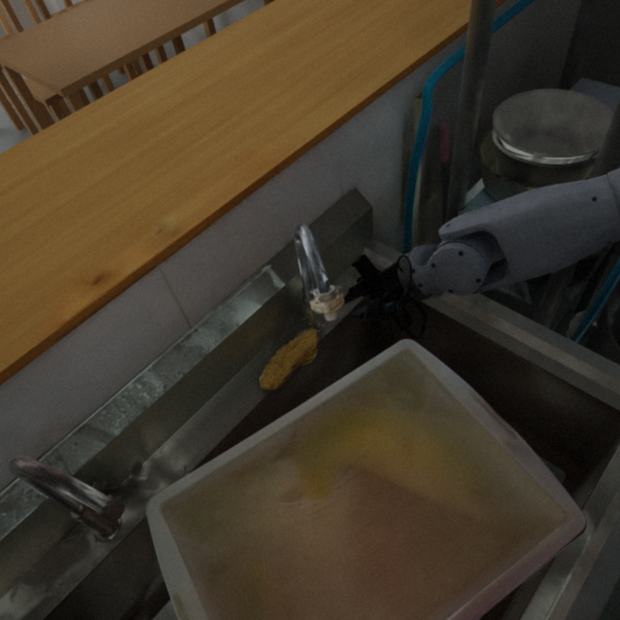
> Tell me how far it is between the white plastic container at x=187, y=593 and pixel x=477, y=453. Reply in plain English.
It's about 45.1 centimetres.
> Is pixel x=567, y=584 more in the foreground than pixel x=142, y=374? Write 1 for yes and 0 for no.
1
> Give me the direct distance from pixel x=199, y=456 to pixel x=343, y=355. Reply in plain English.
About 37.3 centimetres apart.
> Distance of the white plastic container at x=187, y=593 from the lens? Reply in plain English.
It's about 67.7 centimetres away.
